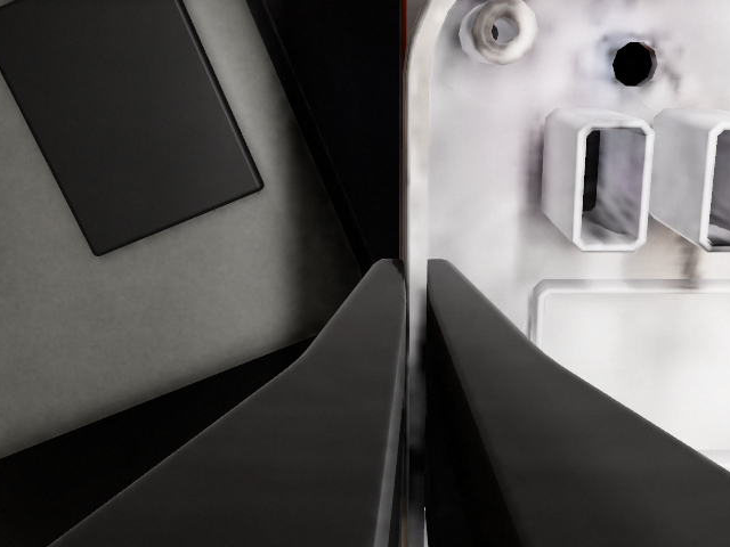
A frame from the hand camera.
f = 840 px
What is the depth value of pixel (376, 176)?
It's roughly 86.9 cm from the lens.
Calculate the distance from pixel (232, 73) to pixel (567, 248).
They're about 57.9 cm apart.
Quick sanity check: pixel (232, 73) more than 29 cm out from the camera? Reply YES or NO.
YES
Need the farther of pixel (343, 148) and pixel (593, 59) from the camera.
Pixel (343, 148), I'd say.
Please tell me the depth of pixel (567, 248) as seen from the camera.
I'd say 10.6 cm.
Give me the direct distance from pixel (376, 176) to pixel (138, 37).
Roughly 30.7 cm.
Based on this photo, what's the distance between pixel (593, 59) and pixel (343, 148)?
My estimate is 77.1 cm.
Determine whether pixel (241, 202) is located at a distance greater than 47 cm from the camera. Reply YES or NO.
YES
